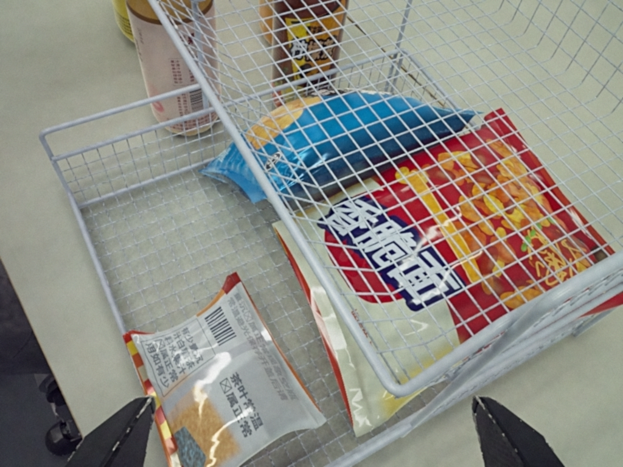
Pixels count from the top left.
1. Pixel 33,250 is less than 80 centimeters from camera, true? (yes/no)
yes
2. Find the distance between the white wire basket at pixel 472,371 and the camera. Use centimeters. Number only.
18.8
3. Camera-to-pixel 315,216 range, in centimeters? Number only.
35.1
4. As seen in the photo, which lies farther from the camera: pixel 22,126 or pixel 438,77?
pixel 438,77
